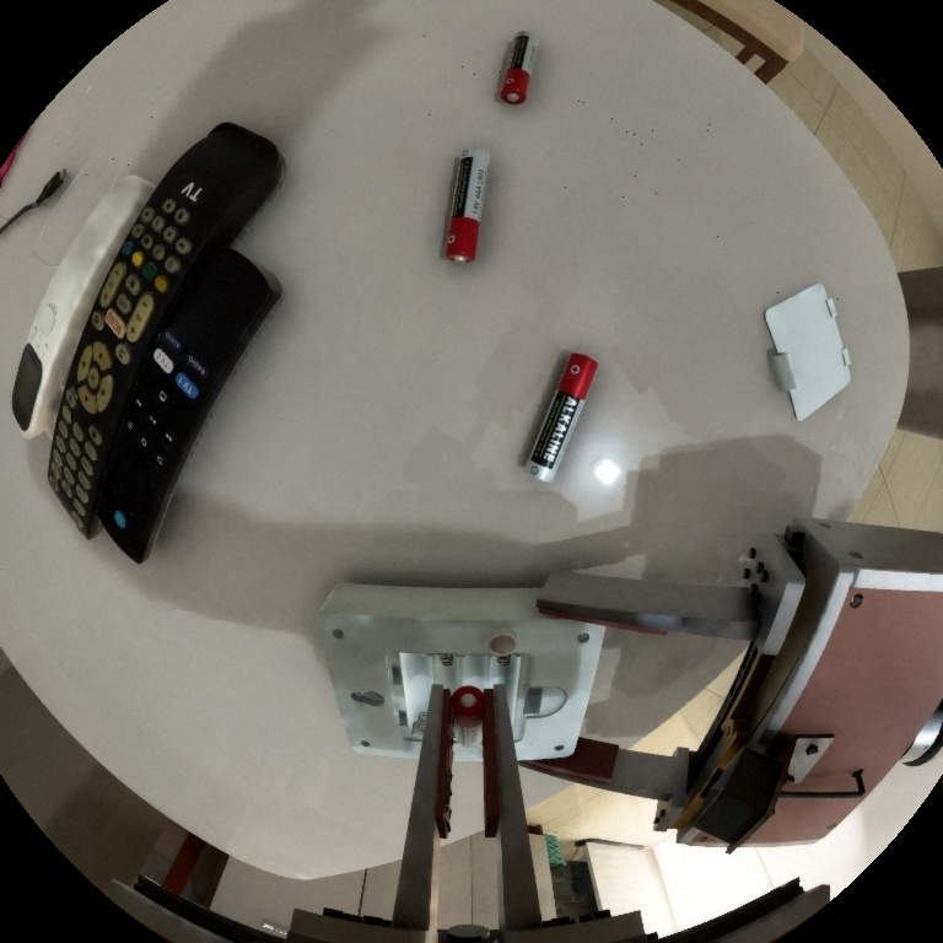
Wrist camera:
Operator: Robot, is the small black remote at (208, 351) under 8 centimetres from your finger tips?
[a] Yes
[b] No
Robot: [b] No
Operator: What move in the gripper's own frame would carry the fingertips to the white battery cover at (808, 316)?
[a] 15.0 centimetres to the right, then 13.1 centimetres up, then 5.9 centimetres forward
[b] 15.0 centimetres to the left, then 13.1 centimetres up, then 5.9 centimetres forward
[c] 15.0 centimetres to the right, then 13.1 centimetres down, then 5.9 centimetres forward
[d] 15.0 centimetres to the left, then 13.1 centimetres down, then 5.9 centimetres forward
Robot: [a] 15.0 centimetres to the right, then 13.1 centimetres up, then 5.9 centimetres forward
Operator: How far laterally do the gripper fingers have to travel to be aligned with the large black remote at (140, 301)?
[a] 12.5 centimetres to the right
[b] 12.5 centimetres to the left
Robot: [b] 12.5 centimetres to the left
Operator: Compute the distance along the gripper's forward axis from the finger tips to the large black remote at (140, 301).
[a] 4.2 centimetres
[b] 8.7 centimetres
Robot: [a] 4.2 centimetres
Operator: The large black remote at (140, 301): how far above or below the gripper axis, as the wrist camera sees it?
[a] 13.3 centimetres up
[b] 13.3 centimetres down
Robot: [a] 13.3 centimetres up
